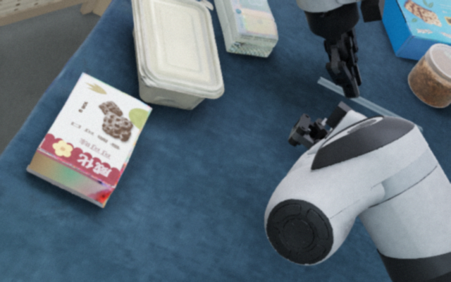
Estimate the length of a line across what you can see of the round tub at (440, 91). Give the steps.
Physical size ≈ 8.2 cm
Edge pixels: (414, 67), (446, 106)
Size in pixels = sqrt((446 - 414)^2 + (106 - 67)^2) = 50 px
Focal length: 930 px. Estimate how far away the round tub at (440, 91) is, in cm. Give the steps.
Distance from the camera = focal length * physical size / size in pixels = 930 * 8.2 / 50 = 152.5 cm
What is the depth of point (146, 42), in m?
1.216
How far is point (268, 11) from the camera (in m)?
1.407
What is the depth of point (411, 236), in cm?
89.7
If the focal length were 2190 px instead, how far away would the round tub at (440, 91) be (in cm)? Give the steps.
Distance from the camera = focal length * physical size / size in pixels = 2190 * 8.2 / 50 = 359.2 cm
